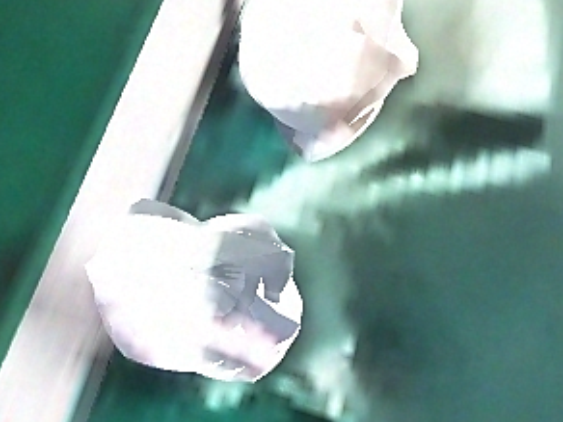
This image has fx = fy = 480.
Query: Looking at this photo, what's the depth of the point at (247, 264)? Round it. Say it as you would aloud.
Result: twenty-two centimetres
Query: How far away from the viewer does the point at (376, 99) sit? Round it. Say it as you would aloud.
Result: twenty-nine centimetres
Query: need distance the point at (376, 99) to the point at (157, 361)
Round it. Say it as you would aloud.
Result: nineteen centimetres
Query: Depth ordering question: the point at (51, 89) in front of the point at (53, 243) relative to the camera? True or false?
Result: false
